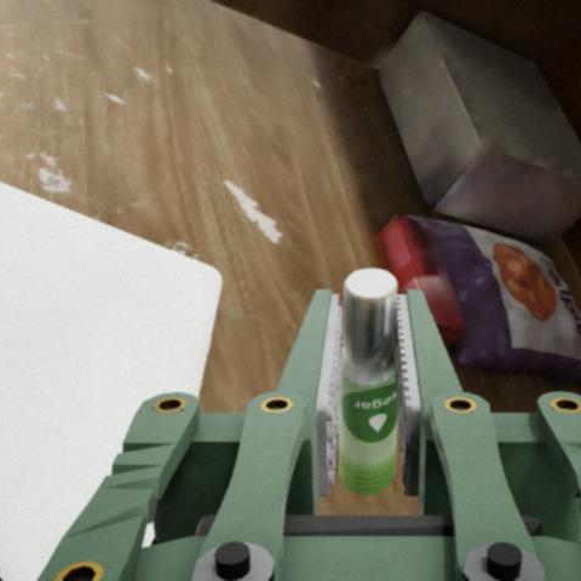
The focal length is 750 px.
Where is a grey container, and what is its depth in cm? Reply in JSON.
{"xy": [518, 138], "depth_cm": 58.7}
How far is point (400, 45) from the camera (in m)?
0.66
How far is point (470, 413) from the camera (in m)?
0.14
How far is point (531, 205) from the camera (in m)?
0.61
